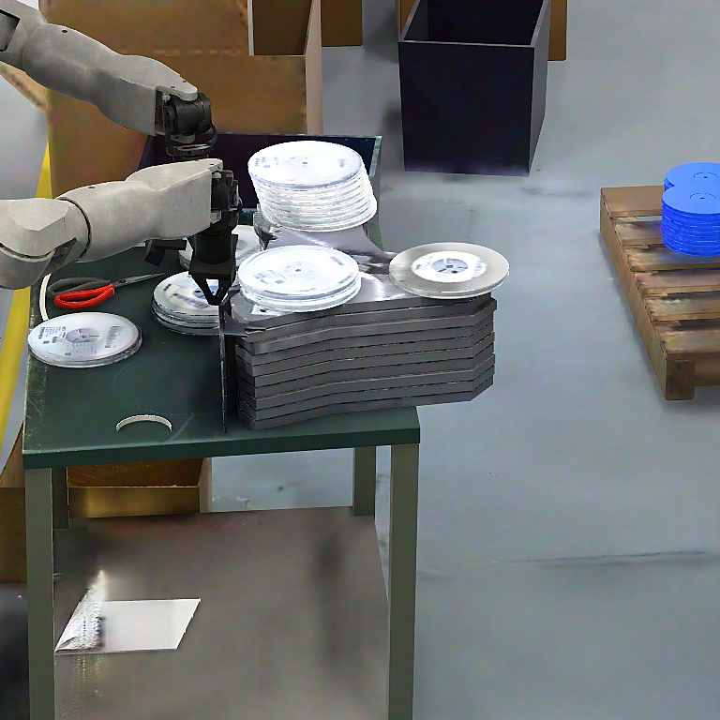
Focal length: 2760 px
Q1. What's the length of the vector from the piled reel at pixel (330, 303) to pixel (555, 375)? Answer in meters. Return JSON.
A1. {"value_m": 1.84}

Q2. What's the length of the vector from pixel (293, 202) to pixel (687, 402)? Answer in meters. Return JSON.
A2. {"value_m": 1.67}

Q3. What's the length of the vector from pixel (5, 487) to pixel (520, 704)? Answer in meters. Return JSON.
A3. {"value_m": 1.02}

